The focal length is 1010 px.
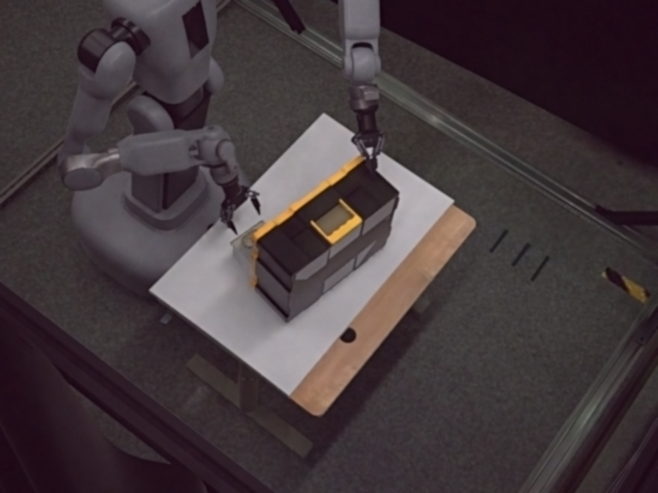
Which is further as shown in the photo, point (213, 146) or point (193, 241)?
point (193, 241)

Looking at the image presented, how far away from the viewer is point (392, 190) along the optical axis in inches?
105.68

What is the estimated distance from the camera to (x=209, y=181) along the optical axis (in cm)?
343.7

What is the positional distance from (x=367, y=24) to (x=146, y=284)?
1.238 metres

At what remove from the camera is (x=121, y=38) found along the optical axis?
239.2cm

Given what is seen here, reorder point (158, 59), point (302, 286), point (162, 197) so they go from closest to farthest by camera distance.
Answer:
point (158, 59), point (302, 286), point (162, 197)

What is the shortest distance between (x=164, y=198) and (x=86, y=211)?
0.316 metres

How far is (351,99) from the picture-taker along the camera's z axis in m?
2.658

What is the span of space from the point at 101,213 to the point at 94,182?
761mm

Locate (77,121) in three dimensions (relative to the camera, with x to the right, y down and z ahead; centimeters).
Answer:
(-62.0, -30.7, 249.5)

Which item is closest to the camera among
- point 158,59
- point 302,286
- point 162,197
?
point 158,59

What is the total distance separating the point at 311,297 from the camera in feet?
9.155

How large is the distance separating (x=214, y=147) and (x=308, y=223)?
1.048ft

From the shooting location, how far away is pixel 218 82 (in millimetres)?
2845

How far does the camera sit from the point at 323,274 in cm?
272.1

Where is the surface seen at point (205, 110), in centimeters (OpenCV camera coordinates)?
(-35.6, -39.1, 291.2)

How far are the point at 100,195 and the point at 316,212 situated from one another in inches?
41.33

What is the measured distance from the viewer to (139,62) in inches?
100.66

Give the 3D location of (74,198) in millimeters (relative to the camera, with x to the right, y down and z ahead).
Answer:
(-859, -160, 3408)

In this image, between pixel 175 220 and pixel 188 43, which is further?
pixel 175 220

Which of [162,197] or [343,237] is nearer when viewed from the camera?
[343,237]

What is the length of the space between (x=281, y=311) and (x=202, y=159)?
46.7 centimetres

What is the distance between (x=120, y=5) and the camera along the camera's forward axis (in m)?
2.400
